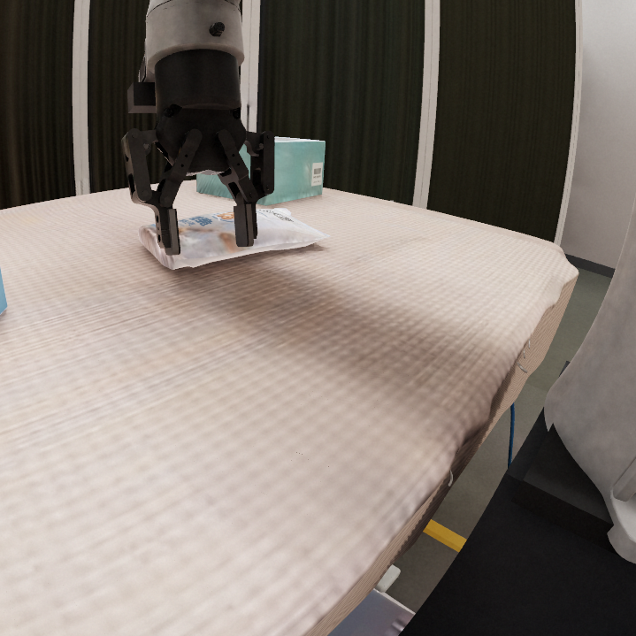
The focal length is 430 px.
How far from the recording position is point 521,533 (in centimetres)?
18.1

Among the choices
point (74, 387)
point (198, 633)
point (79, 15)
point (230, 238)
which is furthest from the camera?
point (79, 15)

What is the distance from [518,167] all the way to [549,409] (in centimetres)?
129.7

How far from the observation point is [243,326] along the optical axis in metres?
0.29

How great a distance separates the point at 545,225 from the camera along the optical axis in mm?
1318

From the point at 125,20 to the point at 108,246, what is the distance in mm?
1011

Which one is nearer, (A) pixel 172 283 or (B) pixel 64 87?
(A) pixel 172 283

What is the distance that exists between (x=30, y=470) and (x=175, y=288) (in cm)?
20.7

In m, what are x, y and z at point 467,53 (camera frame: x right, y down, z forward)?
(0.509, -0.812, 1.114)

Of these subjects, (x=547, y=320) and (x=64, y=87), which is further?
(x=64, y=87)

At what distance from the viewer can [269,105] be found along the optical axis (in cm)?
101.7

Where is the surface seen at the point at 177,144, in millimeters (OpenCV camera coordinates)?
(-111, -139, 307)

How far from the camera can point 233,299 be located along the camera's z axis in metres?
0.32

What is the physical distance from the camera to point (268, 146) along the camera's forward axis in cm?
35.8

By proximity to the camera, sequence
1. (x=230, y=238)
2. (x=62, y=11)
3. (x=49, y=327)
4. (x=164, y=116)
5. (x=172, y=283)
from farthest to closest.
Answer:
(x=62, y=11), (x=230, y=238), (x=172, y=283), (x=164, y=116), (x=49, y=327)

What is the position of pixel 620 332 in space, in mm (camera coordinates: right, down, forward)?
(137, 11, 160)

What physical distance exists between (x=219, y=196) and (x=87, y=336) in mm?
488

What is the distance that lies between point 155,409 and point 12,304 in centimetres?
18.0

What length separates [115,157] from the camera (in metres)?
1.14

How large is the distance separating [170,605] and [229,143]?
32.4 cm

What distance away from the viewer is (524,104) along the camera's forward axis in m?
1.16

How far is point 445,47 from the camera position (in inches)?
43.91

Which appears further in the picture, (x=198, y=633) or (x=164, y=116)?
(x=164, y=116)
